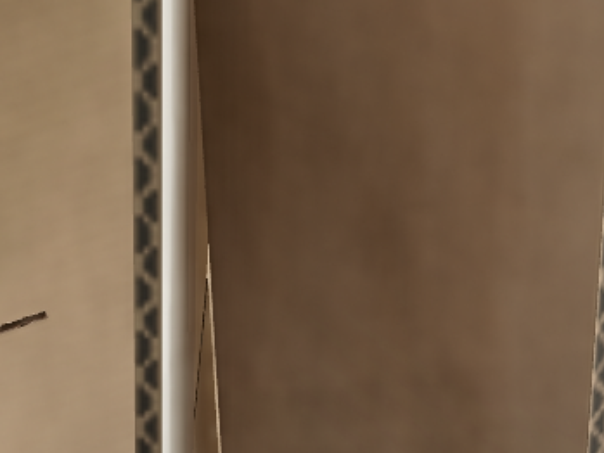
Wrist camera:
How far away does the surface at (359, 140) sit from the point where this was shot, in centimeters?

19.0 cm from the camera.

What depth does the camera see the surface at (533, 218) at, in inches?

Roughly 6.1 in from the viewpoint.

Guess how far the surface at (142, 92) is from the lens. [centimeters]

12.4 cm.

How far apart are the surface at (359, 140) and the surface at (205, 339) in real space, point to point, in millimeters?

About 306 mm apart.

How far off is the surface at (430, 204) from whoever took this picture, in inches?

About 6.9 in.

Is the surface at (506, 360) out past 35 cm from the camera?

no

